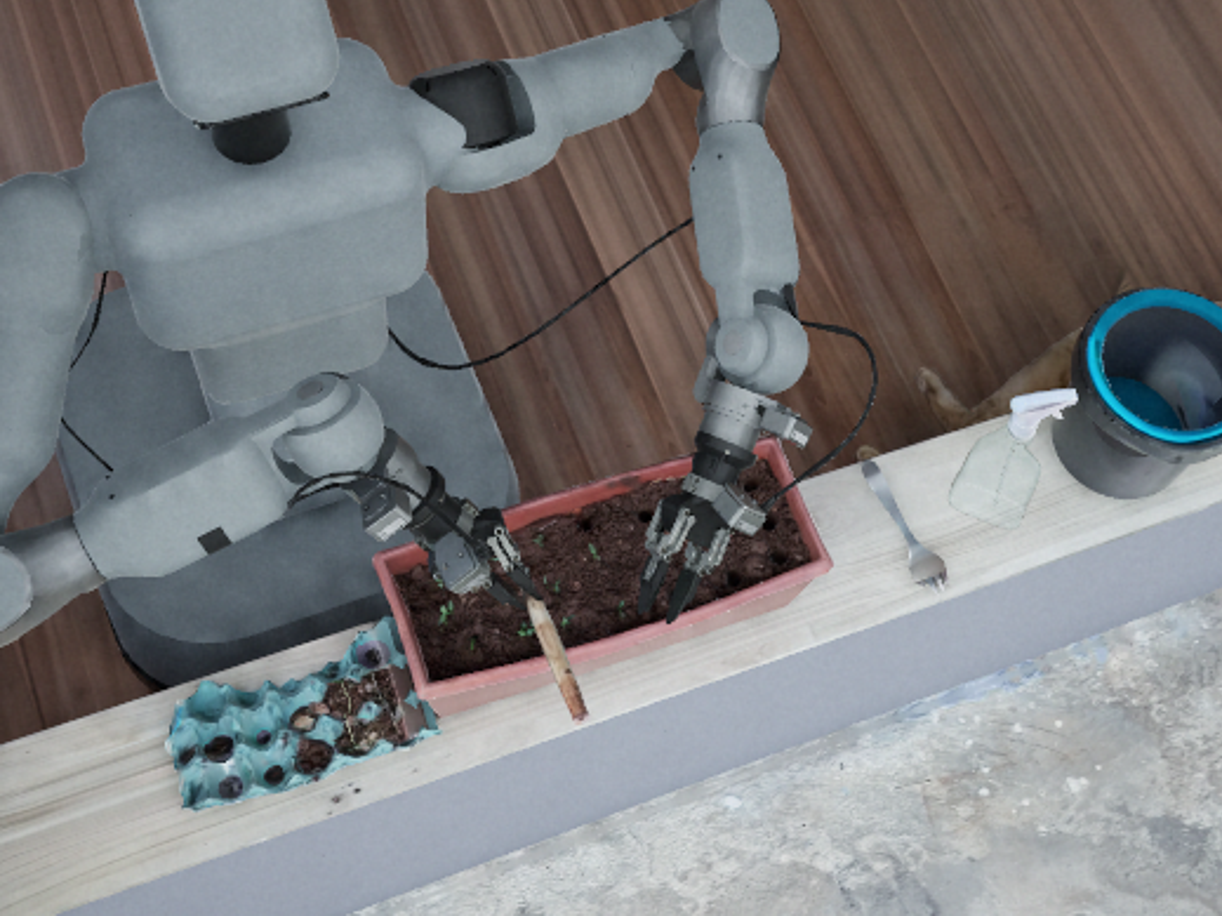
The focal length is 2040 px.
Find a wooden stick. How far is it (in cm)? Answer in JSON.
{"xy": [563, 669], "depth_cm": 203.5}
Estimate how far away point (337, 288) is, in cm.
203.1
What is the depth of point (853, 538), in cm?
255.4
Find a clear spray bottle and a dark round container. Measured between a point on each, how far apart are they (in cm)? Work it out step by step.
Clear spray bottle: at (1001, 467), depth ≈ 246.3 cm
Dark round container: at (1133, 380), depth ≈ 268.3 cm
Difference across the image ≈ 23.0 cm
Depth difference = 268.3 − 246.3 = 22.0 cm
Distance = √(difference across the image² + depth difference²) = √(23.0² + 22.0²) = 31.8 cm
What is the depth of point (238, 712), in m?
2.309
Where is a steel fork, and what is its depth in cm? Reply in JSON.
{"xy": [924, 563], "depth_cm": 253.3}
